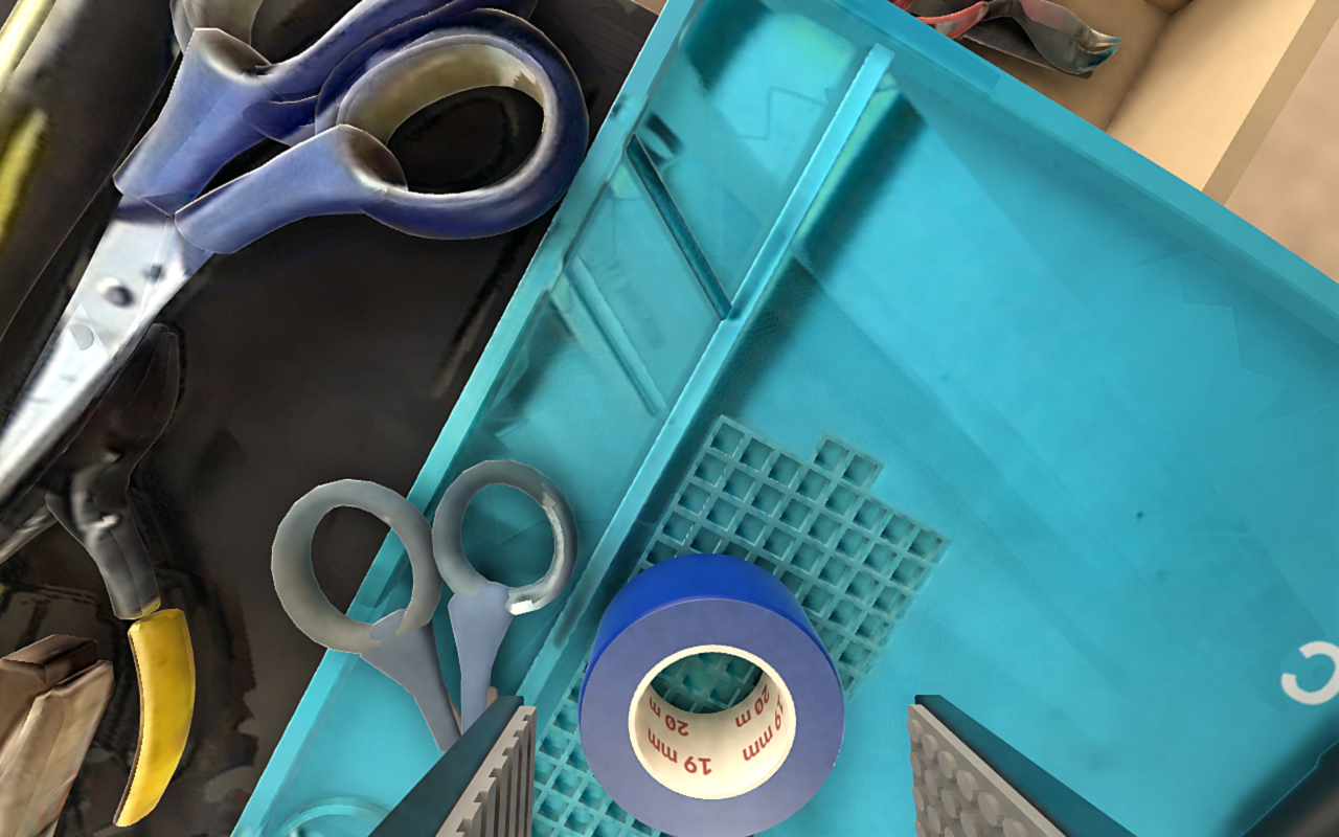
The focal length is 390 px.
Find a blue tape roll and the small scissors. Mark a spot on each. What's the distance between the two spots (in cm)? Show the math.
Blue tape roll: at (684, 761), depth ≈ 8.6 cm
Small scissors: at (482, 613), depth ≈ 8.6 cm
Difference in the image plane ≈ 5.5 cm
Depth difference = 8.6 - 8.6 = 0.0 cm
Straight-line distance = √(difference in the image plane² + depth difference²) = √(5.5² + 0.0²) = 5.5 cm
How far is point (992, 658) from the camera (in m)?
0.100
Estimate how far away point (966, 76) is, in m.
0.081
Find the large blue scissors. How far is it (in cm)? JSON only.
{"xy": [372, 83], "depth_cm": 7.8}
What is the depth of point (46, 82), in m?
0.075
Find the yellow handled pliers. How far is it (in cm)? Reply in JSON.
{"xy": [137, 397], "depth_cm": 8.8}
